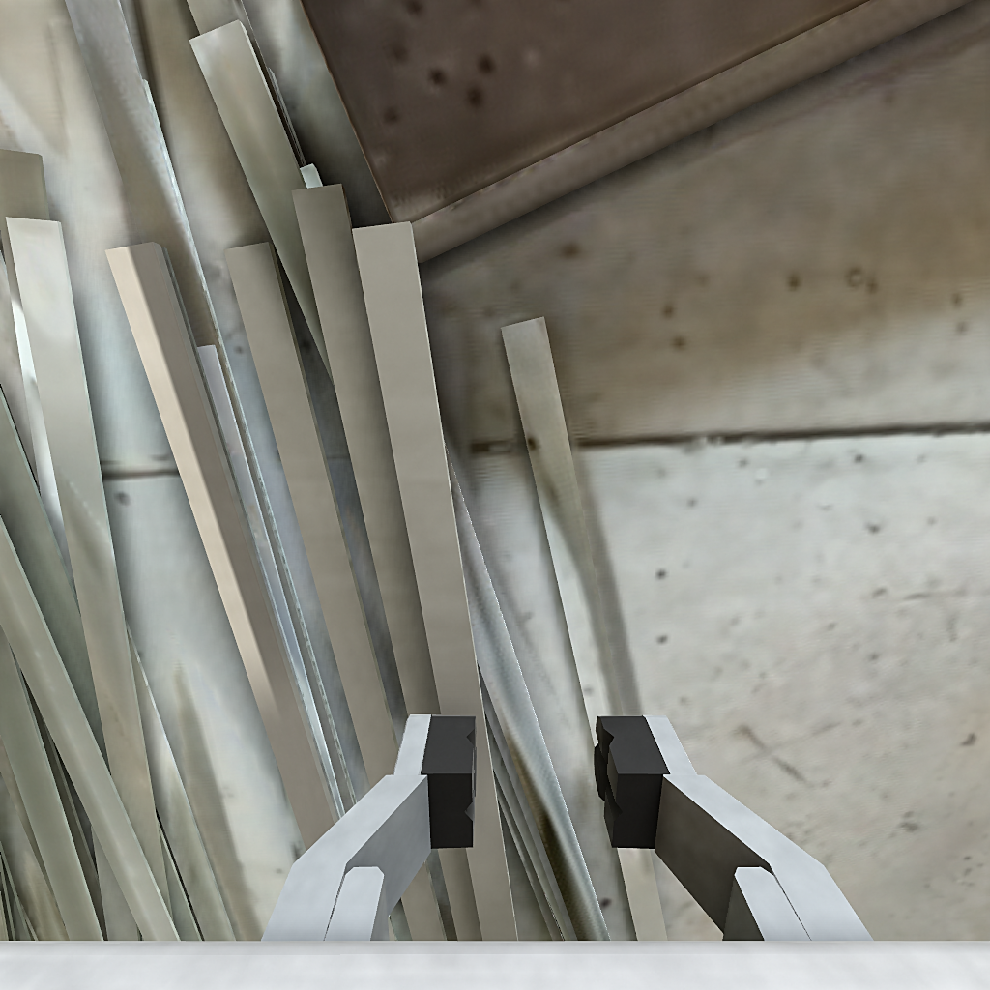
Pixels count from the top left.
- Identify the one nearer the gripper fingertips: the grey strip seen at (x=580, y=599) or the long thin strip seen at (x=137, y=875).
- Closest is the grey strip.
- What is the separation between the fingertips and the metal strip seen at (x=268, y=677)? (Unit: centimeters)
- The gap is 8.4 centimeters.
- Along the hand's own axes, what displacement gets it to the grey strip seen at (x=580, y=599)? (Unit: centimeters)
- Shift 1.8 centimeters right, 1.1 centimeters up and 4.3 centimeters forward.
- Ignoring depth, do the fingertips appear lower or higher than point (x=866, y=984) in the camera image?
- The fingertips are higher in the camera image.
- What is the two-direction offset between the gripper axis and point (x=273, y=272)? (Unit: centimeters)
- The in-plane displacement from the gripper axis to point (x=273, y=272) amounts to 6.6 centimeters left and 10.5 centimeters up.
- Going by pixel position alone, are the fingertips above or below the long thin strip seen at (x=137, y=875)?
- In the photo, the fingertips are above the long thin strip seen at (x=137, y=875).
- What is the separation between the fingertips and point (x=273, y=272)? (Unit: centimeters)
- It's 13.1 centimeters.
